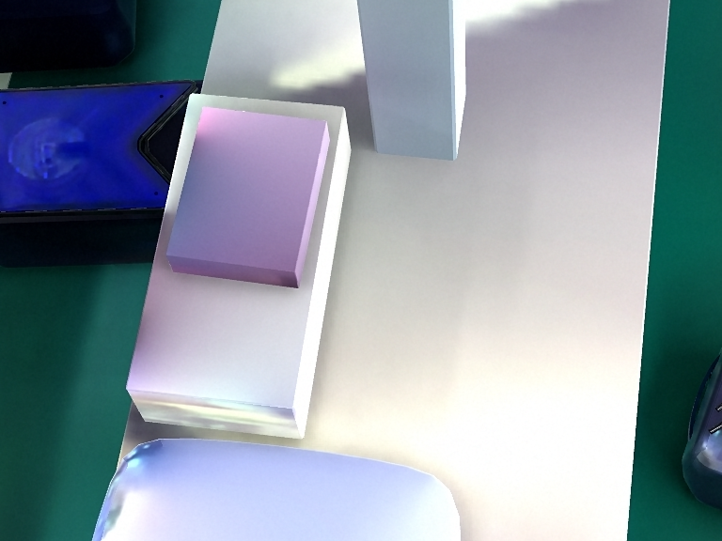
Input: Is the pinkish-purple block near [279, 172] or is pixel [713, 30] the farther one from the camera?
Output: Pixel [713, 30].
Input: What distance is the white box near [243, 338] from the camera at? A rough figure will do.
Output: 83cm.
Input: Of pixel [340, 469] and pixel [82, 69], which is a longer way from the camera?
Output: Pixel [82, 69].
Input: From the camera, how far is pixel [167, 330]? A rough figure will do.
Output: 83cm.
Input: What's the depth of pixel [249, 170] in this frame? A rough figure will do.
Output: 85cm.
